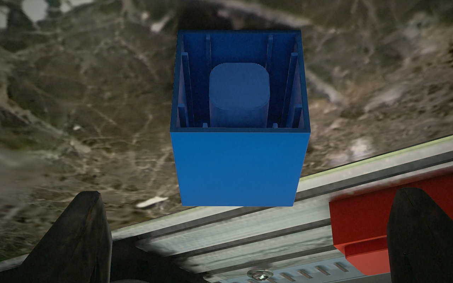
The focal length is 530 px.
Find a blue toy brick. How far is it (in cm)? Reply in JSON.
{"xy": [246, 95], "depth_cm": 12.7}
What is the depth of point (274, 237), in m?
0.255
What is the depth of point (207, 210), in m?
0.227
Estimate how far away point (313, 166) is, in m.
0.194
